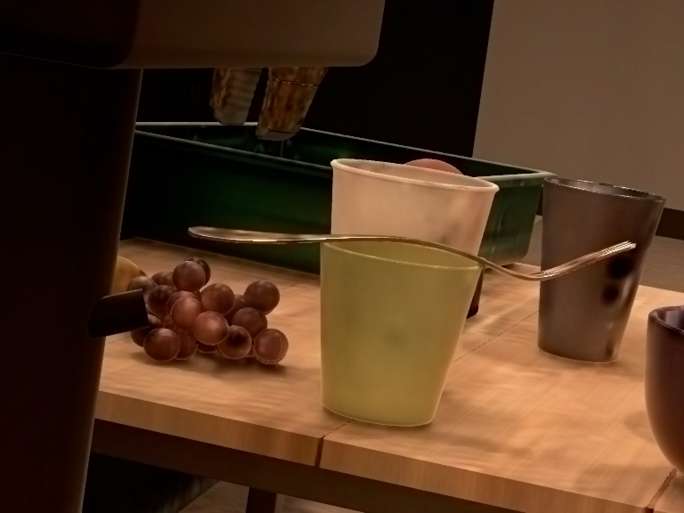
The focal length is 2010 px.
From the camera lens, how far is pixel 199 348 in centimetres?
104.4

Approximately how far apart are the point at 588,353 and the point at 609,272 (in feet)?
0.168

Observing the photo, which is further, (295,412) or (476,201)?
(476,201)

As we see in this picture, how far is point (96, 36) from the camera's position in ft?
0.947

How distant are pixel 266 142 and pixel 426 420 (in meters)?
0.785

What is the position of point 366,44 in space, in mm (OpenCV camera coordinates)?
(6, -49, 464)

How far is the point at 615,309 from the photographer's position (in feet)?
3.935

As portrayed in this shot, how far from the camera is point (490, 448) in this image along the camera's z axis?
92.4 centimetres

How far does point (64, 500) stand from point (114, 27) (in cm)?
13.6

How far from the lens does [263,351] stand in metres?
1.022

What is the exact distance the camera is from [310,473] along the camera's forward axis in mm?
938

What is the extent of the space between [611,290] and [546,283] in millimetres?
40

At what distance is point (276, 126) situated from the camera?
1408 millimetres

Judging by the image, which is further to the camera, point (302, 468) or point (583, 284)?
point (583, 284)

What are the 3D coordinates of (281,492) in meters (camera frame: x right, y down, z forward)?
(-0.028, 0.111, 0.943)

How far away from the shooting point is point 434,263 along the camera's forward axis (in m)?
0.984

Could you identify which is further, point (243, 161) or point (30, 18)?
point (243, 161)
